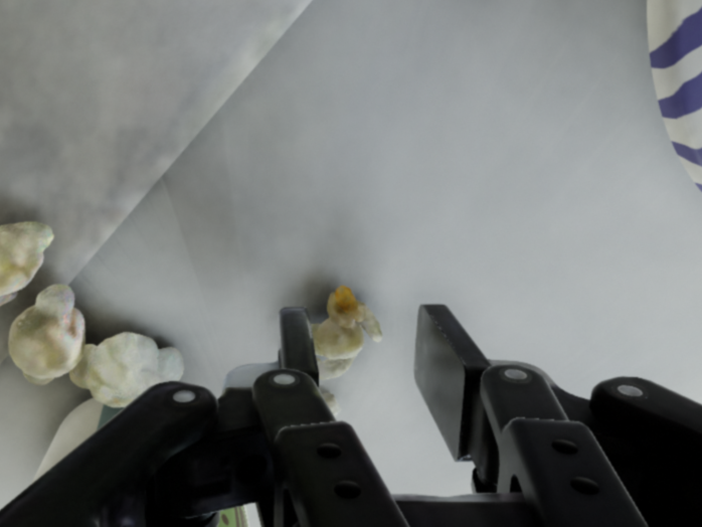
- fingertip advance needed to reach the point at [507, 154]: 7 millimeters
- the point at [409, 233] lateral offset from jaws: right by 14 millimeters
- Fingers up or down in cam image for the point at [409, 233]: up
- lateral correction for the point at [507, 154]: right by 36 millimeters
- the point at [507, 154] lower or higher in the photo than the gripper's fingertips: higher
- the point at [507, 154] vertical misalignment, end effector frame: up by 47 millimeters
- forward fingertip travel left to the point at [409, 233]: 12 millimeters
